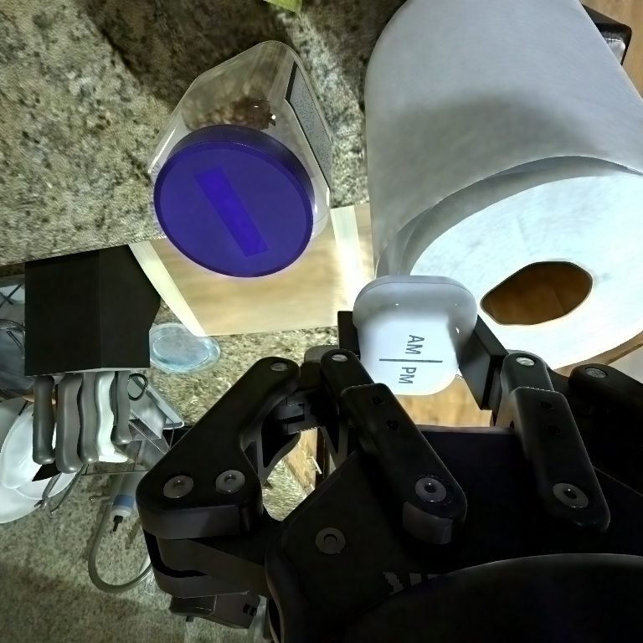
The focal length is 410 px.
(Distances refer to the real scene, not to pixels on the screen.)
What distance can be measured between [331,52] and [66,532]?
1441mm

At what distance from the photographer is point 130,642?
4.695 ft

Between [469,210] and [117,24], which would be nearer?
[469,210]

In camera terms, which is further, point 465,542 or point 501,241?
point 501,241

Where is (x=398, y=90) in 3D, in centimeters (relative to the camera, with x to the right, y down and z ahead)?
(4.5, -13.7, 24.4)

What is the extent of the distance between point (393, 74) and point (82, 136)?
1.121ft

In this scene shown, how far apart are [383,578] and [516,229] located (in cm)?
14.8

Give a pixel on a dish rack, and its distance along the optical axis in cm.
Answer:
[154, 410], 98.2 cm

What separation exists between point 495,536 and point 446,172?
0.139 metres

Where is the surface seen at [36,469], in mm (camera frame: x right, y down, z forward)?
(-598, 310, 863)

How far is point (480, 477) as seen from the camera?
86 millimetres

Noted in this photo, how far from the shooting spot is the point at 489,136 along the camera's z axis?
16.4 centimetres

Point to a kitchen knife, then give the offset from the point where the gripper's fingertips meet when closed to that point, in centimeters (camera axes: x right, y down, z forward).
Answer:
(69, 430), offset (-38.9, 14.9, 40.2)

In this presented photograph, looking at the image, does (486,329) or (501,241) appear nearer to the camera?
(486,329)

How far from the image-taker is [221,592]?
86 millimetres

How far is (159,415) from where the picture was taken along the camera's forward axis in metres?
1.000

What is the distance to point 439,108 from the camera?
196mm

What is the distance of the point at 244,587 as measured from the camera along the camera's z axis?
0.260 ft

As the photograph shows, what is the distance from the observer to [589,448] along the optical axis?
12.2 cm

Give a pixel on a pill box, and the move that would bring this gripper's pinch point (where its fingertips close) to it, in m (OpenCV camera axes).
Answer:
(414,347), offset (-0.001, 0.006, -0.022)
